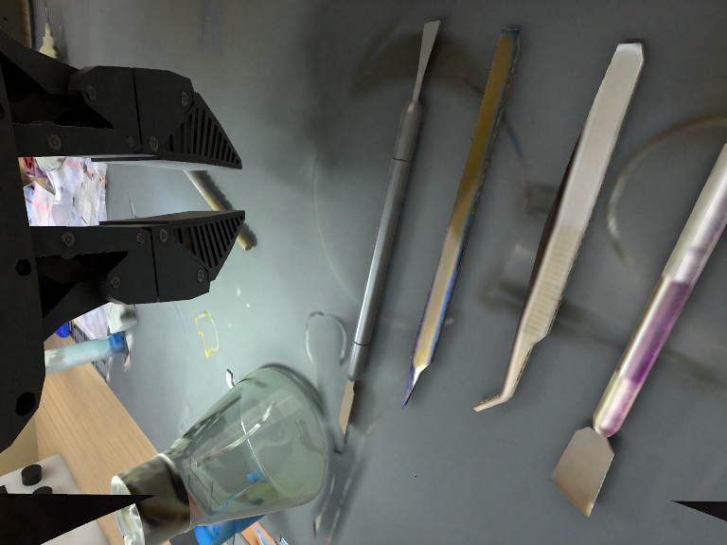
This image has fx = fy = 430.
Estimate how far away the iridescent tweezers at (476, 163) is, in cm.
15.7
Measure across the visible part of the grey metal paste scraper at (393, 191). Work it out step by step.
Physical span ≈ 18.0 cm
Opposite edges: (341, 427), (432, 21)
Span in pixels = √((432 − 341)² + (427 − 21)²) = 416 px
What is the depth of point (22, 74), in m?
0.09
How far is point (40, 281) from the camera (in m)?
0.10
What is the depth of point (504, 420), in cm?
16.0
